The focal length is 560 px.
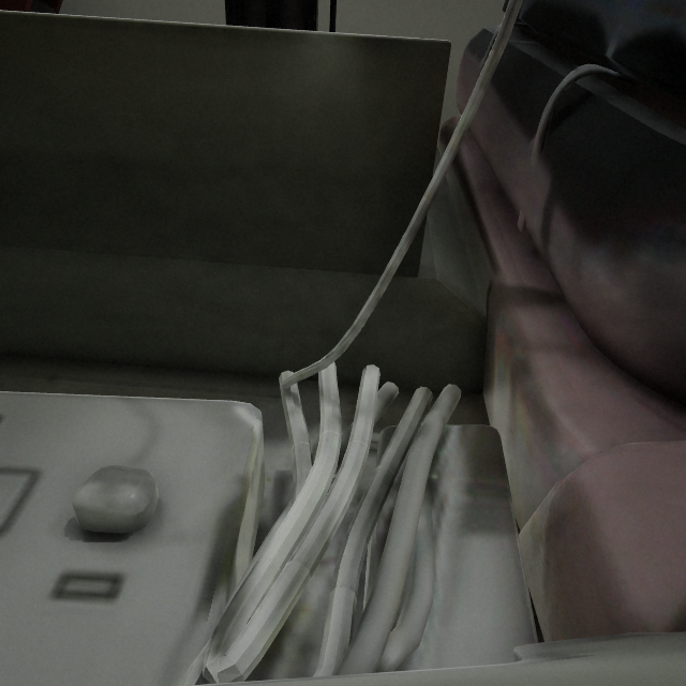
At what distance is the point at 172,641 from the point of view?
4.46 inches

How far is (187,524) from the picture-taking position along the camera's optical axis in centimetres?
13.7

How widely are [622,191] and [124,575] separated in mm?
154

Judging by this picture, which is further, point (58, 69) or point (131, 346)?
point (131, 346)

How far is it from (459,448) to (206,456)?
7.1 cm

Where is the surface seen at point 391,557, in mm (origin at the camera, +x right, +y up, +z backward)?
(9, -41, -107)

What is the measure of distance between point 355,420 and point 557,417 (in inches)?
2.13

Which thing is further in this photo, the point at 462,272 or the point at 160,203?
the point at 462,272

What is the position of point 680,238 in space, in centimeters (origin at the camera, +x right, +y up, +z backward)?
(7.8, 2.4, -13.1)

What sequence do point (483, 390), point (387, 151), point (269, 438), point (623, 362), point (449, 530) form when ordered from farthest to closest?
point (483, 390) → point (269, 438) → point (387, 151) → point (623, 362) → point (449, 530)

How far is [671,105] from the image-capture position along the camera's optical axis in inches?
6.35

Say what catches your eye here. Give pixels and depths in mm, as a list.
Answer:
- small white knob (113, 490): 132 mm
- coiled white cable (252, 630): 102 mm

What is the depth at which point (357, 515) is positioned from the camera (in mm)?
133

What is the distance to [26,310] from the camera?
225mm

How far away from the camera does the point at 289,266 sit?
0.207 metres

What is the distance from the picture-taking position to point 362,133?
17.9 cm

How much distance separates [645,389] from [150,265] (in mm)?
171

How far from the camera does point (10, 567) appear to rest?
12.5cm
